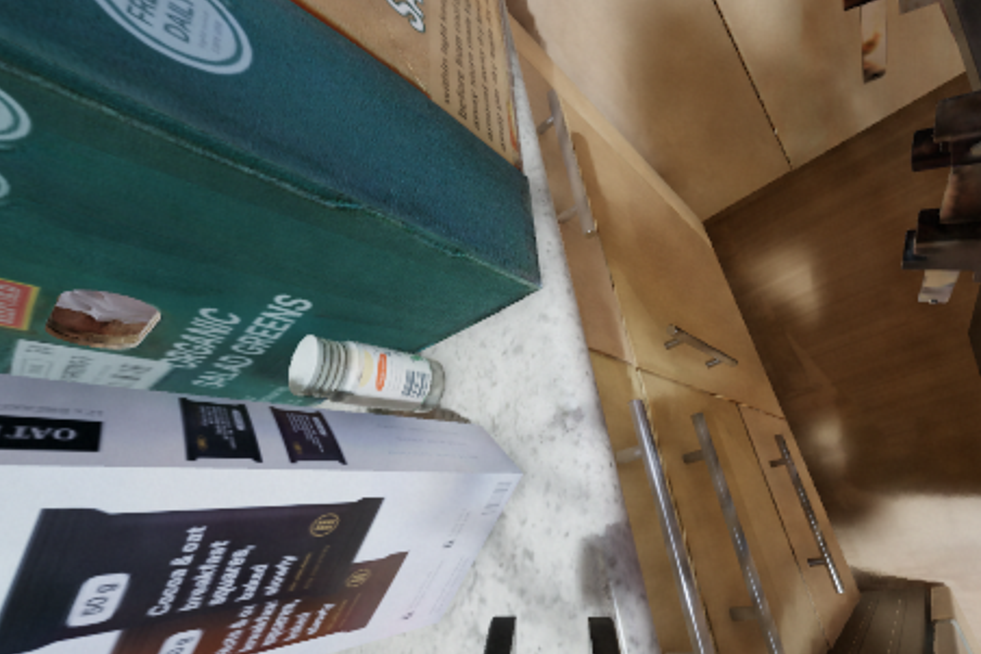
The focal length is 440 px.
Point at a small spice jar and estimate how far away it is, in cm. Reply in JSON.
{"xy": [344, 376], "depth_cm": 29.4}
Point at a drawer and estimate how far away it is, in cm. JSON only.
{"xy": [734, 563], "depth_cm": 40.8}
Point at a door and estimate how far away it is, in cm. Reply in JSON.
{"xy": [652, 250], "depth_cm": 63.5}
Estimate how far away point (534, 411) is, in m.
0.287
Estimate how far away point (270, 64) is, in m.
0.197
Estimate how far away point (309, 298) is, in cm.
28.1
